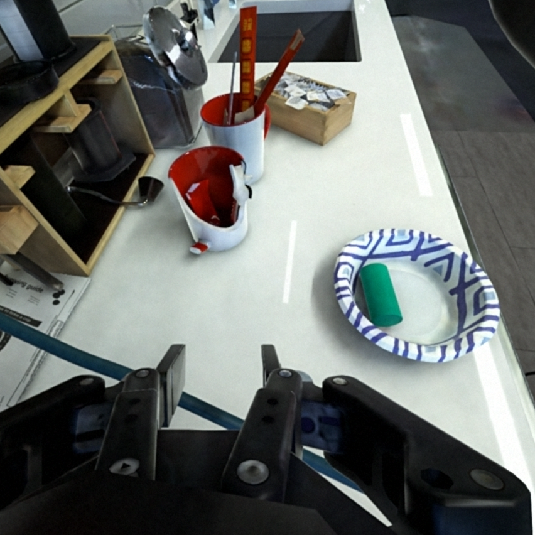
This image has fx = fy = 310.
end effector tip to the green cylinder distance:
23 cm
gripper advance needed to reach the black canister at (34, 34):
17 cm
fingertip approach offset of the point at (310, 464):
3 cm
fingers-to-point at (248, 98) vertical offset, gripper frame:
up by 27 cm
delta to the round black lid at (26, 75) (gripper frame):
left by 23 cm, up by 25 cm, forward by 17 cm
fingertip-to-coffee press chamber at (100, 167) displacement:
left by 21 cm, up by 18 cm, forward by 31 cm
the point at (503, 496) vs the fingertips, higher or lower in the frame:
lower
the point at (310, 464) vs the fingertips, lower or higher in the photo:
lower
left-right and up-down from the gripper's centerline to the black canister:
left by 22 cm, up by 29 cm
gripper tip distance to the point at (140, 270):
27 cm
